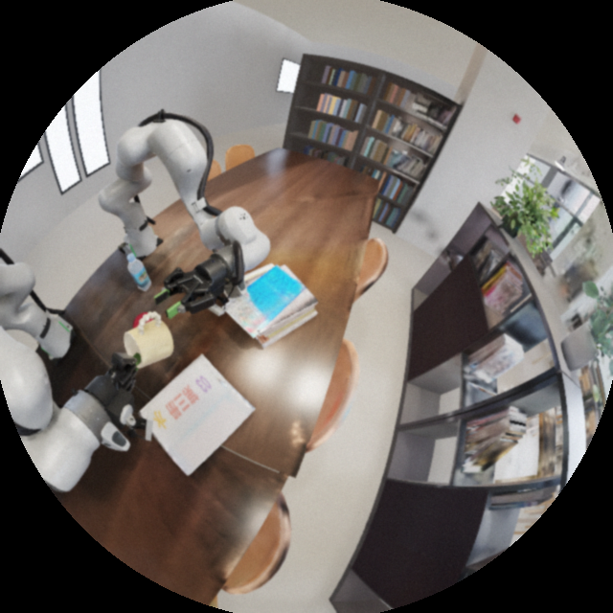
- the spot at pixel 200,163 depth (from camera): 16 in
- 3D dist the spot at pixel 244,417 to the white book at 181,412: 7 in
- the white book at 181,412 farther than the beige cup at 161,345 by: 5 in
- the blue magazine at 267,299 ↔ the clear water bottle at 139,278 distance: 20 in
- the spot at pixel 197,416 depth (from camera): 20 in
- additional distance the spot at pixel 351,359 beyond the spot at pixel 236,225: 9 in
